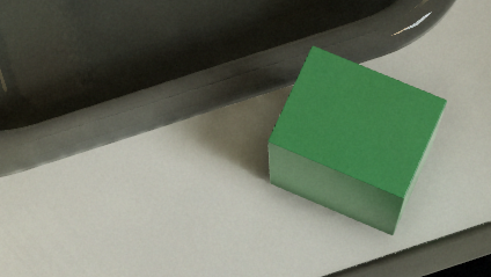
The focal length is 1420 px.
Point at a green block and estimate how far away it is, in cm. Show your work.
Position in the image: (353, 152)
Edge pixels: (282, 109), (422, 169)
Apparent size = √((422 − 282)² + (169 − 109)²) = 152 px
Real size ≈ 3.6 cm
Distance from the camera = focal length × real size / apparent size = 1420 × 3.6 / 152 = 33.6 cm
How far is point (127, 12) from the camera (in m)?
0.455
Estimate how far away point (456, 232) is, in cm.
36.9
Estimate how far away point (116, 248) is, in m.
0.374
